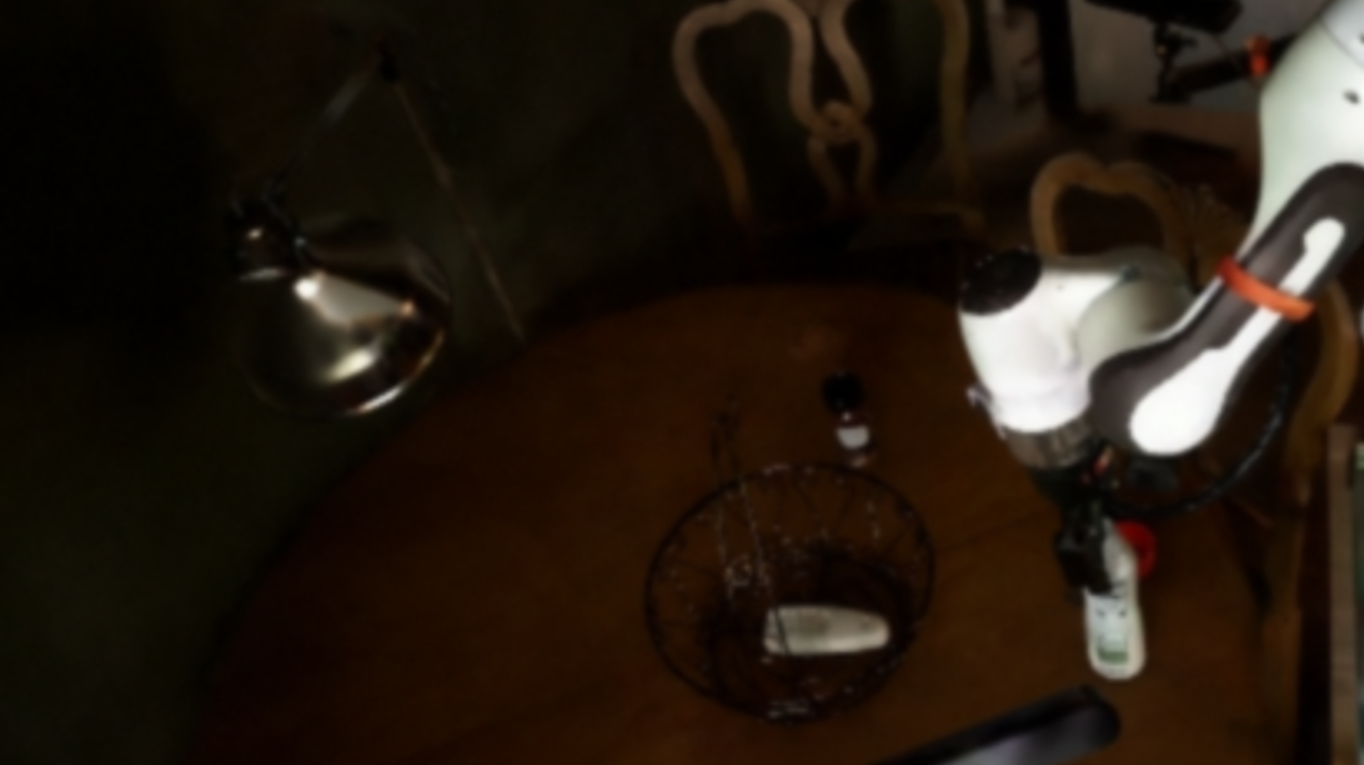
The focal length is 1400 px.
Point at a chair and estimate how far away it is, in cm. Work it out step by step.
Position in the image: (833, 124)
Opposite edges: (715, 156), (964, 128)
Size in pixels = √((964 - 715)² + (156 - 128)²) = 251 px
Physical size ≈ 41.3 cm
Distance from the camera = focal length × physical size / size in pixels = 1400 × 41.3 / 251 = 230.4 cm
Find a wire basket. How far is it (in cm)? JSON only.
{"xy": [810, 706], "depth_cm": 131.1}
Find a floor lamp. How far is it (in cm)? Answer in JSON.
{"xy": [304, 327], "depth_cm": 120.5}
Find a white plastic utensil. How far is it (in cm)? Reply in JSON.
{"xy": [820, 626], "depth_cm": 147.6}
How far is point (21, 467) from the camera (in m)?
1.54
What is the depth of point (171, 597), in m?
1.74
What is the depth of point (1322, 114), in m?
0.93
